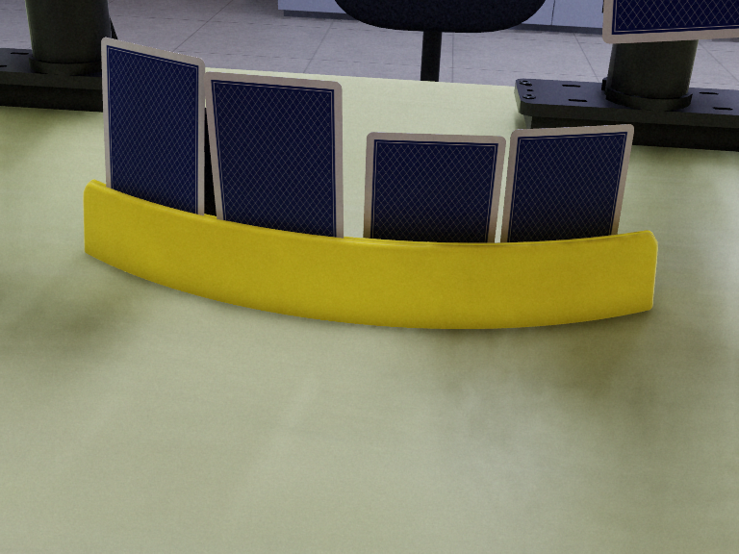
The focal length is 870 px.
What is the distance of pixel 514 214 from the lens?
42.1 cm

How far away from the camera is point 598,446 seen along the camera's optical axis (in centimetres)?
35.1

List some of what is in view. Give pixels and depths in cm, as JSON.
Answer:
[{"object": "yellow card rack", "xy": [217, 264], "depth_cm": 43.0}]

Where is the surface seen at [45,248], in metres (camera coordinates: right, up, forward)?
(-0.181, 0.016, 0.485)

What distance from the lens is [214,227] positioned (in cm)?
42.1

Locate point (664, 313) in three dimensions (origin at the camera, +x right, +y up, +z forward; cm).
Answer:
(15.2, -1.9, 44.7)

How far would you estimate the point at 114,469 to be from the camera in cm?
32.8

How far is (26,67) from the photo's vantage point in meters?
0.693

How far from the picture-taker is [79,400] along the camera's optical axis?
1.197 feet

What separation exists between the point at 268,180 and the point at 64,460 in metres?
0.152

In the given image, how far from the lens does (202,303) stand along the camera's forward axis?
43.9 centimetres

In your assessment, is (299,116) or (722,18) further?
(299,116)

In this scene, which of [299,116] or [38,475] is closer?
[38,475]

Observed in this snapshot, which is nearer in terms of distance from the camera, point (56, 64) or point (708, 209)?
point (708, 209)

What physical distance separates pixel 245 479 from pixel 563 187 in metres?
0.207

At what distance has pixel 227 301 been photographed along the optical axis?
0.438 m

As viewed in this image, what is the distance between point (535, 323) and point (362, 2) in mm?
1194

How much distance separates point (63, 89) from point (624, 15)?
0.489 m
